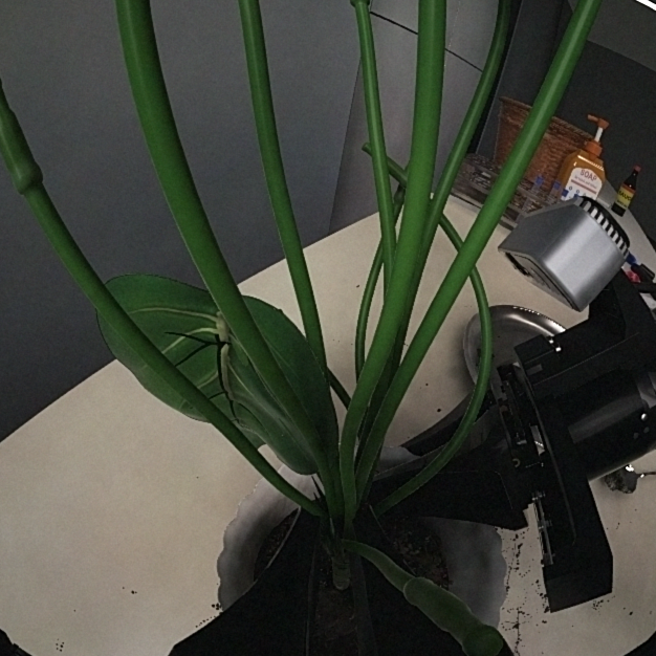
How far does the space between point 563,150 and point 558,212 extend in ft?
2.42

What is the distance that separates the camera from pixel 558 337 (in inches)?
4.97

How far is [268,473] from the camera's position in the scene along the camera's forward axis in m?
0.07

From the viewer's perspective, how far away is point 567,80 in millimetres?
28

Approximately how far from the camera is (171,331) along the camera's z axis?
8.1cm

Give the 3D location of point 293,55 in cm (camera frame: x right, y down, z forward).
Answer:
(-7.0, -55.6, 53.4)

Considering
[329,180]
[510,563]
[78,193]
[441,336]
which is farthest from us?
[329,180]

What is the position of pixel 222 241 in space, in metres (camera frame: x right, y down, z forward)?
(-0.236, -0.194, 0.720)

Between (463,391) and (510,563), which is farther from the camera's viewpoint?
(463,391)

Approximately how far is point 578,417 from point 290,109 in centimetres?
75.4

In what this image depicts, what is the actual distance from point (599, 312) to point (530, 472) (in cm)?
7.9

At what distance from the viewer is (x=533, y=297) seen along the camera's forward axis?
431mm

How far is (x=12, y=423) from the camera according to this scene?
0.46 m

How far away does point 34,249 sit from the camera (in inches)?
14.90

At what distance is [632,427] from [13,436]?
15.57 inches

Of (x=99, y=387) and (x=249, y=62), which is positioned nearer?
(x=249, y=62)

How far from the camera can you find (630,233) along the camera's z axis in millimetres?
884
